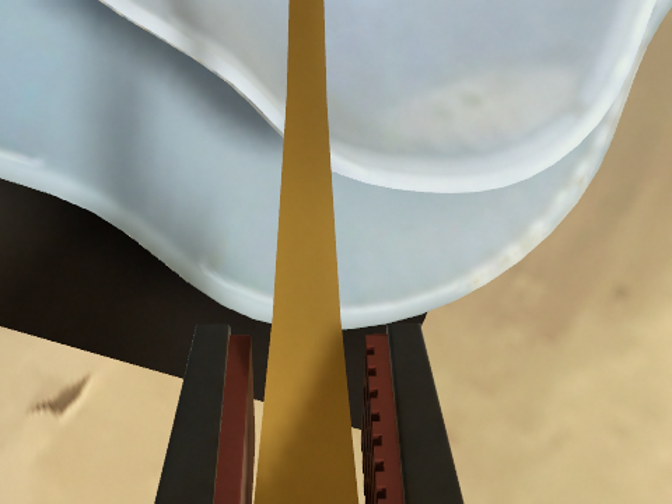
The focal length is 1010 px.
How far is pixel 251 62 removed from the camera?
19.4cm

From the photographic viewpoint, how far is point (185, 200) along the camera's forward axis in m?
0.227

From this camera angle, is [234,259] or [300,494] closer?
[300,494]

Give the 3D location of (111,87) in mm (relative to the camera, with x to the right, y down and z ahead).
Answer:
(-49, -36, 218)

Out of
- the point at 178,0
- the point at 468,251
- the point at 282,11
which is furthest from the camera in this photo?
the point at 468,251

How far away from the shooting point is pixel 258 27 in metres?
0.214

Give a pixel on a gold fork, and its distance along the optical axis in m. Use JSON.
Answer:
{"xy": [321, 447], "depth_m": 0.131}

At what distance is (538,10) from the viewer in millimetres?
243

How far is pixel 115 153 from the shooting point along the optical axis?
21.5 cm

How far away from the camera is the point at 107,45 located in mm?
219

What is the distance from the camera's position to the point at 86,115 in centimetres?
21.2

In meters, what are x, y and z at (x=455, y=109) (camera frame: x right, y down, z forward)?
(0.027, -0.033, 0.233)

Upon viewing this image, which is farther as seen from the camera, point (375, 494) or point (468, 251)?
point (468, 251)

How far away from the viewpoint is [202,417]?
4.91 inches

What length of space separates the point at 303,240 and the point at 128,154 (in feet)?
0.316

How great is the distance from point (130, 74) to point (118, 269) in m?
0.048

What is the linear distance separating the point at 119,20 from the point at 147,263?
0.059m
